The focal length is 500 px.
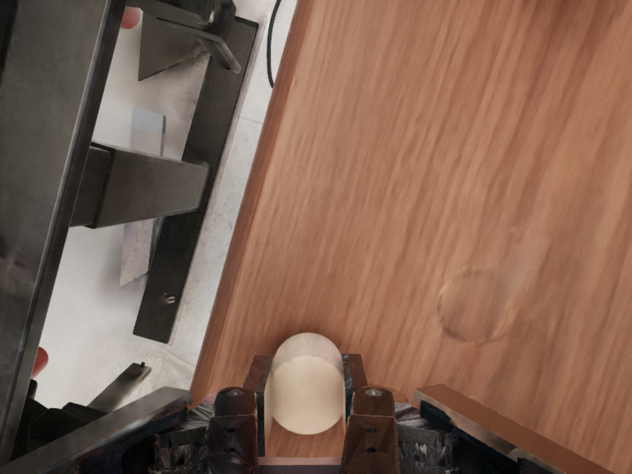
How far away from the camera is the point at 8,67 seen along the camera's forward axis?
0.22 meters

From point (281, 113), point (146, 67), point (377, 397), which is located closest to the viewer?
point (377, 397)

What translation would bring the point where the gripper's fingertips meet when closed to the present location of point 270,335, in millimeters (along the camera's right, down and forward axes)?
(-16, -14, 16)

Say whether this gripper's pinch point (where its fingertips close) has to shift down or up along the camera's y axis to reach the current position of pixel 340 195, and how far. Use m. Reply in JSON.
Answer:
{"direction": "up", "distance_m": 0.071}

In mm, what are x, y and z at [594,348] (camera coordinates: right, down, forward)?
(116, 46, 208)

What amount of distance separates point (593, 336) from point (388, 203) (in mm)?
102

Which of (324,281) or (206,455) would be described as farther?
(324,281)

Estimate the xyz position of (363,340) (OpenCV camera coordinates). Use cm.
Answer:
(2.0, 4.3, 20.7)

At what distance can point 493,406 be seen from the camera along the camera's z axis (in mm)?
210

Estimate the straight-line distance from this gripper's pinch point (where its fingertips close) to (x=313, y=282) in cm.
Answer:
3.8

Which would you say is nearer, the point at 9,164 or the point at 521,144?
the point at 521,144

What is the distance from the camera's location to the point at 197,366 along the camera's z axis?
21.3 cm

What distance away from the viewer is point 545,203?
20.2cm

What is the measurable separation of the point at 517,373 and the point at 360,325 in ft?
0.23

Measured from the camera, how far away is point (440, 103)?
7.81 inches

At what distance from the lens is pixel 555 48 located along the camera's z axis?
197 millimetres

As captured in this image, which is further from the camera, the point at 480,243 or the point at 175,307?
the point at 175,307

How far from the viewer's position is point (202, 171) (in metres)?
0.85

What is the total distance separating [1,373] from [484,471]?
0.22m

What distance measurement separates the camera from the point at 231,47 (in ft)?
2.88

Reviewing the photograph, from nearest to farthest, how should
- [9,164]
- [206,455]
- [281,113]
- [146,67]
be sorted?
[206,455] < [281,113] < [9,164] < [146,67]

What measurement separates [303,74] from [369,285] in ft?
0.29

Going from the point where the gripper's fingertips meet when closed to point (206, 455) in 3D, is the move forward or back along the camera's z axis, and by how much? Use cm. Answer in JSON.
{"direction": "back", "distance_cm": 8.7}

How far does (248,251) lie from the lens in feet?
0.67

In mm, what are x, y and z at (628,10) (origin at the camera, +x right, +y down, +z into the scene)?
(123, -89, 196)

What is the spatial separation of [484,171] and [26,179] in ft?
0.65

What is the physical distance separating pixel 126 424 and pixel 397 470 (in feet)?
0.22
